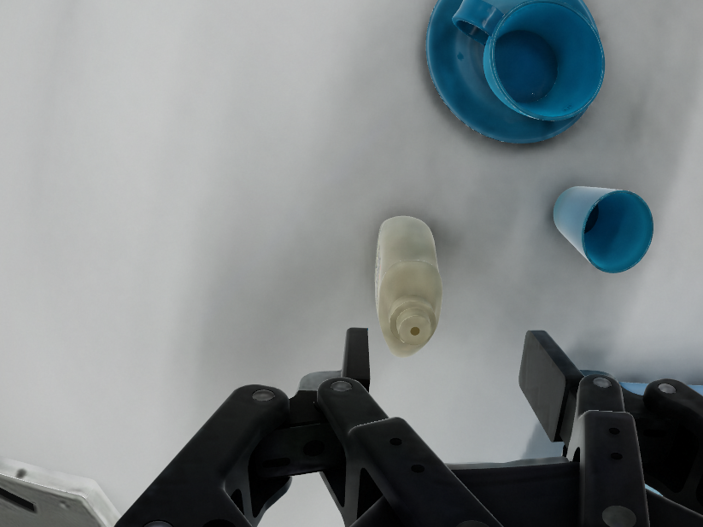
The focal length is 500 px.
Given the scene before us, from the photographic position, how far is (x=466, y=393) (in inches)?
11.94

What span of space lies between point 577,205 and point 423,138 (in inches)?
3.47

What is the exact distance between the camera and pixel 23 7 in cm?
23.9

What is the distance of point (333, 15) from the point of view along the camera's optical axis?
9.56 inches

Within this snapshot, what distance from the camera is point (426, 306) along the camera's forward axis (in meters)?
0.199

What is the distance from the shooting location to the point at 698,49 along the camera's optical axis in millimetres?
239

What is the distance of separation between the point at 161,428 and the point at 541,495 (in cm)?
29.5

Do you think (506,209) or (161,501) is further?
(506,209)

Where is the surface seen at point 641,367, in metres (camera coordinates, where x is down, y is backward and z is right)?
(0.073, -0.298, 0.196)

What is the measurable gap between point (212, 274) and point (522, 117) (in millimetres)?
195

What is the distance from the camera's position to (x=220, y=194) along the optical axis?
0.889 feet

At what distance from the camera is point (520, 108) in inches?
8.27

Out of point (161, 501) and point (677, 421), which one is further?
point (677, 421)

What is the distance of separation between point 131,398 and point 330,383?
0.246 meters

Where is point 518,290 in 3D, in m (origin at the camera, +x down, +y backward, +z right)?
(0.017, -0.284, 0.098)

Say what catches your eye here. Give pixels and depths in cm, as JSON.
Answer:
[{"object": "gray metal mounting plate", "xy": [77, 520], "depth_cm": 32.3}, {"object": "small blue cup", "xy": [591, 229], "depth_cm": 26.8}, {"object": "detergent bottle", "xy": [412, 290], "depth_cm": 20.6}]

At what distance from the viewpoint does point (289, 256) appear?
280mm

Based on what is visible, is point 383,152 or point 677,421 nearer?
point 677,421
